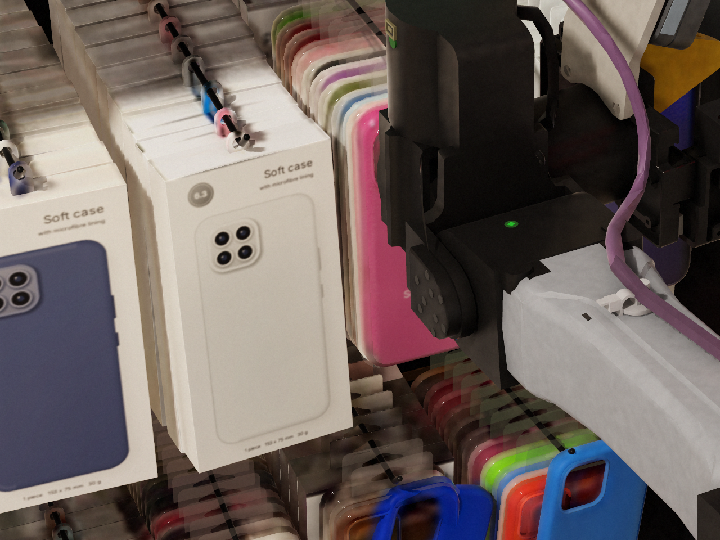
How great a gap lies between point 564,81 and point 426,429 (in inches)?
14.47

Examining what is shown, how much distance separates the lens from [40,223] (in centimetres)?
122.1

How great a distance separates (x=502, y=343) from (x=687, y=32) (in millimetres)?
178

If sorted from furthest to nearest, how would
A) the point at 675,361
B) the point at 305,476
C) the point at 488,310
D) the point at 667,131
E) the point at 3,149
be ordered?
the point at 305,476
the point at 3,149
the point at 667,131
the point at 488,310
the point at 675,361

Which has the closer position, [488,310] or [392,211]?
[488,310]

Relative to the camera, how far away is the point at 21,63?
132.1 centimetres

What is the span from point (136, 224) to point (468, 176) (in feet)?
0.965

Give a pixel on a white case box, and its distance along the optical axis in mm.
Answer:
(267,241), 1261 mm

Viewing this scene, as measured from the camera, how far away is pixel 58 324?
1.253m

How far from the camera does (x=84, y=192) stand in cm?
122.1

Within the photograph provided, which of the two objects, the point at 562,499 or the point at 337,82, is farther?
the point at 562,499

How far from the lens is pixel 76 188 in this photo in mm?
1224

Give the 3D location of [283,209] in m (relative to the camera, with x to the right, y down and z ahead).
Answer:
(-0.039, -0.031, 1.256)

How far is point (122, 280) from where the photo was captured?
125.3cm

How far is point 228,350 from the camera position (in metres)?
1.282

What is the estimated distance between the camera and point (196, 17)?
1.354 meters

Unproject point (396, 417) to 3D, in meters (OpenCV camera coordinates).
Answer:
(0.022, 0.087, 1.469)

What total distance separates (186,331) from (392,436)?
227 mm
